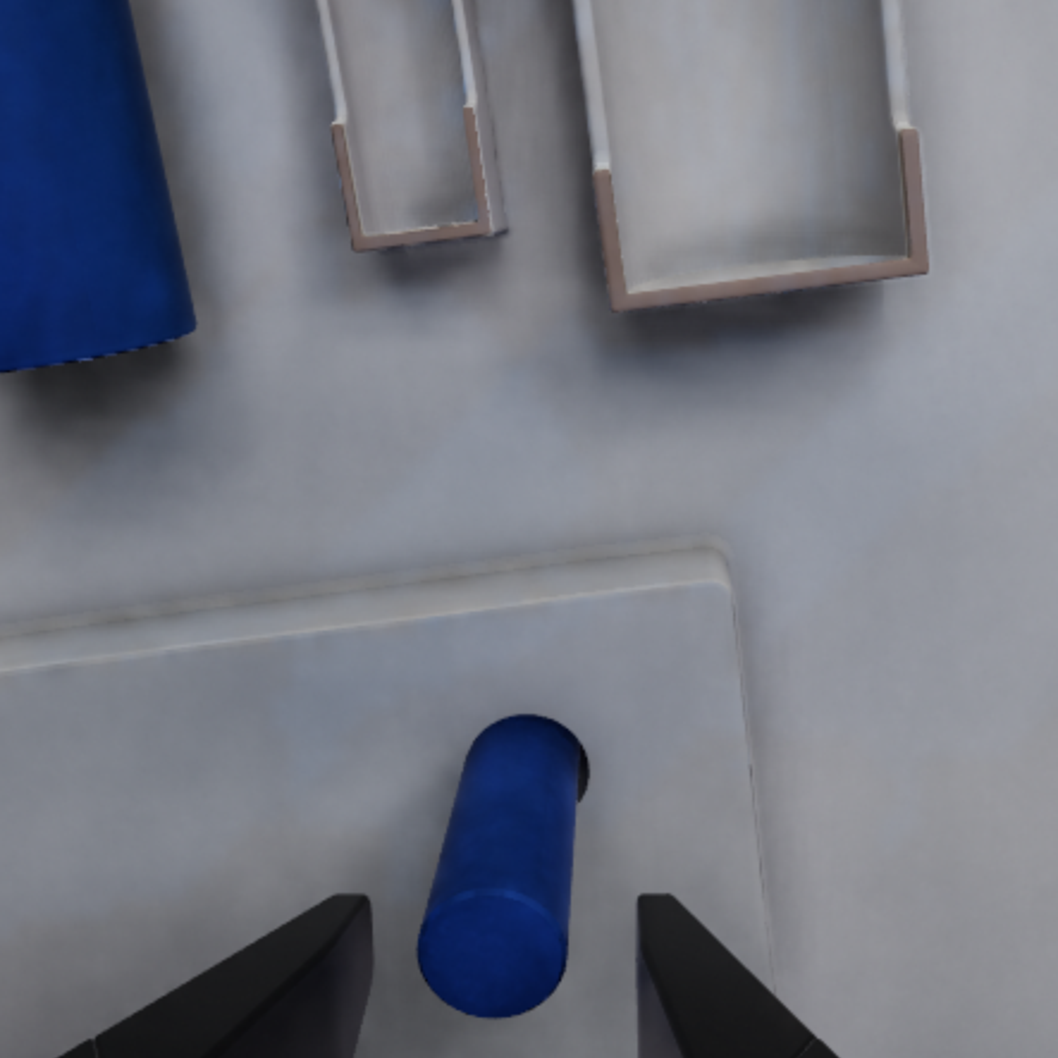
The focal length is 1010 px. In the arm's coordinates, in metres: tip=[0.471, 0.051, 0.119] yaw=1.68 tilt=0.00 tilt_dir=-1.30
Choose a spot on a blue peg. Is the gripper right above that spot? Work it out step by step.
Blue peg: at (512, 801)
Spot straight below the gripper: (536, 725)
Offset right in the image ≈ 0.000 m
Offset up in the image ≈ 0.008 m (as if seen from straight overhead; perspective puts the point's pixel below the landing spot)
Image right, in the arm's axes = (cos(yaw), sin(yaw)) = (cos(1.68), sin(1.68)) = (-0.109, 0.994)
Image up, in the arm's axes = (-sin(yaw), cos(yaw)) = (-0.994, -0.109)
Move = offset right × image right + offset up × image up = 0.000 × (-0.109, 0.994) + 0.008 × (-0.994, -0.109) = (-0.008, -0.001) m
Goal = tip + move = (0.471, 0.051) + (-0.008, -0.001) = (0.463, 0.050) m
Distance to move = √((-0.008)² + (-0.001)²) = 0.008 m
Lined up (within 0.02 m)? 0.008 < 0.02, so yes
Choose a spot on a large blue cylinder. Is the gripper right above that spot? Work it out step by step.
Large blue cylinder: at (10, 108)
Spot straight below the gripper: (536, 725)
Offset right in the image ≈ -0.053 m
Offset up in the image ≈ 0.088 m
Image right, in the arm's axes = (cos(yaw), sin(yaw)) = (cos(1.68), sin(1.68)) = (-0.109, 0.994)
Image up, in the arm's axes = (-sin(yaw), cos(yaw)) = (-0.994, -0.109)
Move = offset right × image right + offset up × image up = -0.053 × (-0.109, 0.994) + 0.088 × (-0.994, -0.109) = (-0.082, -0.062) m
Goal = tip + move = (0.471, 0.051) + (-0.082, -0.062) = (0.389, -0.011) m
Distance to move = √((-0.082)² + (-0.062)²) = 0.103 m
Lined up (within 0.02 m)? 0.103 ≥ 0.02, so no
